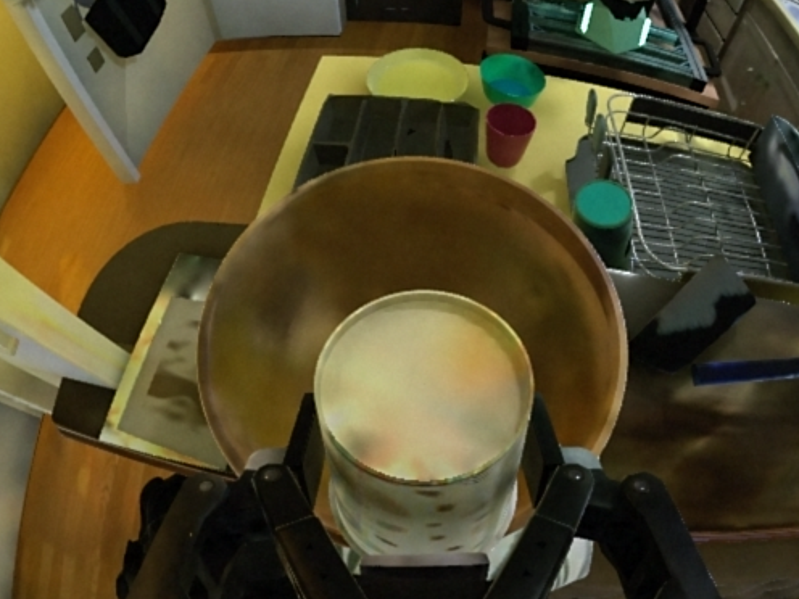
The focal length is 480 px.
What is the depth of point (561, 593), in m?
0.744
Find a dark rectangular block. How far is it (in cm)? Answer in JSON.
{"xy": [675, 350], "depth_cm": 38.6}
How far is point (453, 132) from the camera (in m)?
0.741
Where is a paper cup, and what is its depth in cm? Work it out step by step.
Location: (408, 382)
Opposite edges: (320, 425), (529, 419)
Apparent size = sqrt((529 - 320)^2 + (425 - 419)^2) = 209 px
Real size: about 5.6 cm
Distance = focal length * real size / apparent size = 480 * 5.6 / 209 = 12.9 cm
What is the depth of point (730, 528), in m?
0.353
